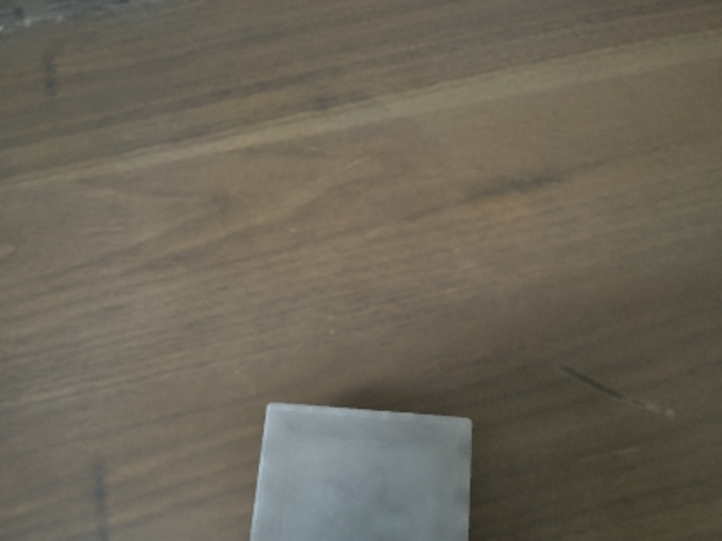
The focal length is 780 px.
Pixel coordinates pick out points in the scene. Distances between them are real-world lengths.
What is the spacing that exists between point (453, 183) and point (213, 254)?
0.088 meters

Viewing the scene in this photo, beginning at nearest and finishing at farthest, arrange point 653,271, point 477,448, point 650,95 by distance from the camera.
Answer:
point 477,448
point 653,271
point 650,95

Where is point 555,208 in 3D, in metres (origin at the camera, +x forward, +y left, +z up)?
(0.274, -0.069, 0.022)

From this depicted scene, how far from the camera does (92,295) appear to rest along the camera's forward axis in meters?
0.263

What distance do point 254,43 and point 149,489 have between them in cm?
16.8

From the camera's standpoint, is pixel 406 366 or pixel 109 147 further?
pixel 109 147

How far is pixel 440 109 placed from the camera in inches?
11.36

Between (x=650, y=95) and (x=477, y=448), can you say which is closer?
(x=477, y=448)

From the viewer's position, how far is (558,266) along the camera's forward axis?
26.6 cm

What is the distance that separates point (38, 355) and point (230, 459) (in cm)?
7.3

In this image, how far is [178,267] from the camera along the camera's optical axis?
0.267 metres

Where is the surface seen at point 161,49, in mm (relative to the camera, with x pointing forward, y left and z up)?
(298, 76, 85)

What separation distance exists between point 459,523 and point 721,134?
7.26 inches

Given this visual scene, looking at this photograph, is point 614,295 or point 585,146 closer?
point 614,295

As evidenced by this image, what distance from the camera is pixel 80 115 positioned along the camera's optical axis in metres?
0.288

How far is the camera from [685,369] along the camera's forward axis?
0.830 feet

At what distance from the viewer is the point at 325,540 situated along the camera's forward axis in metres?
0.186

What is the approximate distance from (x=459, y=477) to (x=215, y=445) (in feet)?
0.293

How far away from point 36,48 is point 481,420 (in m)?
0.216

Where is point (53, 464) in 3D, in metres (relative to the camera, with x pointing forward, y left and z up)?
(0.244, 0.096, -0.060)

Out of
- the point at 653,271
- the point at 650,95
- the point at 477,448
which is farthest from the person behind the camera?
the point at 650,95

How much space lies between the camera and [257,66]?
0.969ft

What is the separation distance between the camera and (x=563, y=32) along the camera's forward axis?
30.0cm
